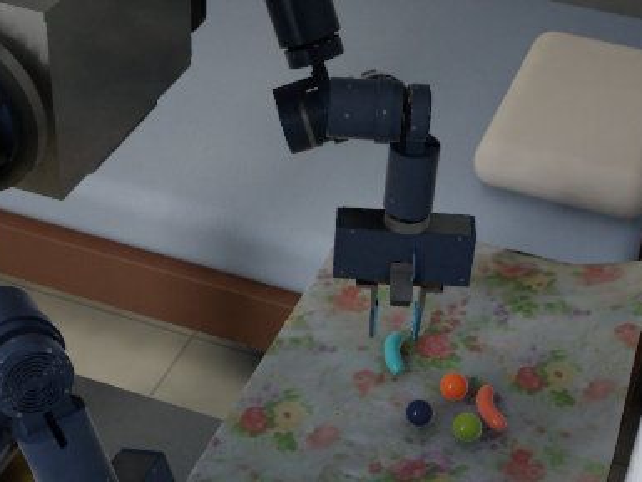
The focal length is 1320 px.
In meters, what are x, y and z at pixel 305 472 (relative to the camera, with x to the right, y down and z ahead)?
(-0.018, 0.260, 1.475)

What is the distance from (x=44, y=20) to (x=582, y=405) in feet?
2.624

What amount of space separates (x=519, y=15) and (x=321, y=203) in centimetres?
91.0

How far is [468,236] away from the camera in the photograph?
1491mm

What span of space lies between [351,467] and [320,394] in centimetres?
12.3

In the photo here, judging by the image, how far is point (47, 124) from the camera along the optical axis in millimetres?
1220

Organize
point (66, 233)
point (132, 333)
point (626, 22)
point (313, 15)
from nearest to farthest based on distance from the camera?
point (313, 15) < point (66, 233) < point (132, 333) < point (626, 22)

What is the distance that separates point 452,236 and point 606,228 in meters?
1.014

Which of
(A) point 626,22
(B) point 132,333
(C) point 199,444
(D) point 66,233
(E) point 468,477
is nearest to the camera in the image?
(E) point 468,477

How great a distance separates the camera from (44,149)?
3.951 feet

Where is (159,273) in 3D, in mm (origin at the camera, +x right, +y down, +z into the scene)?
(-307, 62, 2503)

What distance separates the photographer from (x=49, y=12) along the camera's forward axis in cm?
115.4

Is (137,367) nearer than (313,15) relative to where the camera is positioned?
No

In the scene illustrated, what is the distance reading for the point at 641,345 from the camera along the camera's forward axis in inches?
66.86

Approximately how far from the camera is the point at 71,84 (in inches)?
48.25

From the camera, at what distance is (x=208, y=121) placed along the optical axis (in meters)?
2.664

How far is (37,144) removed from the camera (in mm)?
1184

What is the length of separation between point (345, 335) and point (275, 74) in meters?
1.261

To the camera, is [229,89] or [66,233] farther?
[229,89]

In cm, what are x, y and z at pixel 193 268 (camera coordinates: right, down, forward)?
(-24.4, 5.3, 250.7)

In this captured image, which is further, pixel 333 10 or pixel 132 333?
pixel 132 333

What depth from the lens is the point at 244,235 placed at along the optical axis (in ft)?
7.884

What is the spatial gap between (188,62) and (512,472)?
0.589 metres
